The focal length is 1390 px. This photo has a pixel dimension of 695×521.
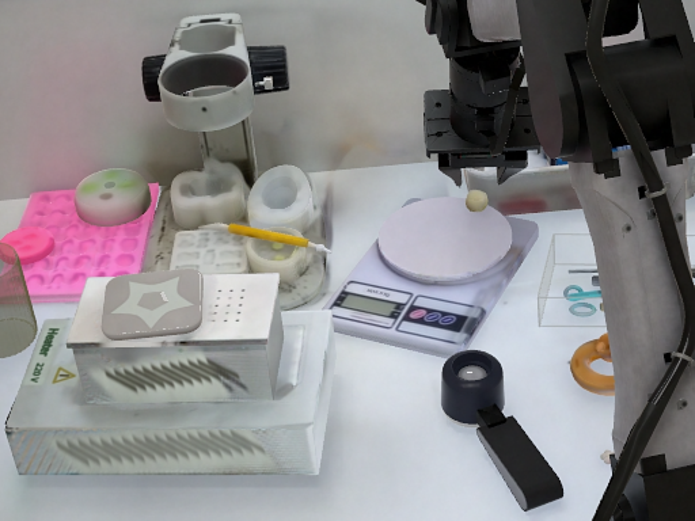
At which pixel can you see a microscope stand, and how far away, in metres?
(209, 56), 1.255 metres

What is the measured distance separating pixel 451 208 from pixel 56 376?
1.397ft

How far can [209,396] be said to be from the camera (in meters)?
1.075

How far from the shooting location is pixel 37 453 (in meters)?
1.084

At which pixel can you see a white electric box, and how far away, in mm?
[200,418], 1064 mm

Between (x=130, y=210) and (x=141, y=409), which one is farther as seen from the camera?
(x=130, y=210)

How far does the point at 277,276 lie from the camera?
1095 millimetres

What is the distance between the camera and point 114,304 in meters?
1.070

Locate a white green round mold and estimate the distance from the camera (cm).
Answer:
(109, 200), 137.5 cm

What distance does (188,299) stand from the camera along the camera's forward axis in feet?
3.506

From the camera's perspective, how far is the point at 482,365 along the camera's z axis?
1.125 meters

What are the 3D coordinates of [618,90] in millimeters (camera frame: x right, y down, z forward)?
(155, -98, 796)

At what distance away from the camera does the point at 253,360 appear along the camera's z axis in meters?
1.049

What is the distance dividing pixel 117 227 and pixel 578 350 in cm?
48.5

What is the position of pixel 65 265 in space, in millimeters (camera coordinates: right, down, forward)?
(-271, 5, 1336)

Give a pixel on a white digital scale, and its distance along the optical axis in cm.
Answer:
(447, 278), 126.1 cm

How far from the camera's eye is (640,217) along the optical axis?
32.66 inches

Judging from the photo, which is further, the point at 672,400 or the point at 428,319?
the point at 428,319

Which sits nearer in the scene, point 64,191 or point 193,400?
point 193,400

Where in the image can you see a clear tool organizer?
[570, 314]

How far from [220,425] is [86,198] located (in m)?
0.410

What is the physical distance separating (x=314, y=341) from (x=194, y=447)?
0.133 metres
